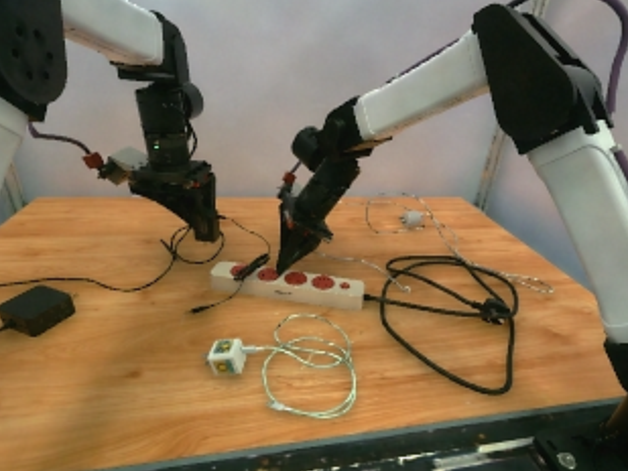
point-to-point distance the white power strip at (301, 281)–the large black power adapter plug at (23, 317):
36.6 centimetres
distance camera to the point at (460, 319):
56.5 centimetres
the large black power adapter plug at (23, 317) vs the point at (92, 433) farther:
the large black power adapter plug at (23, 317)
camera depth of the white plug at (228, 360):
43.1 centimetres
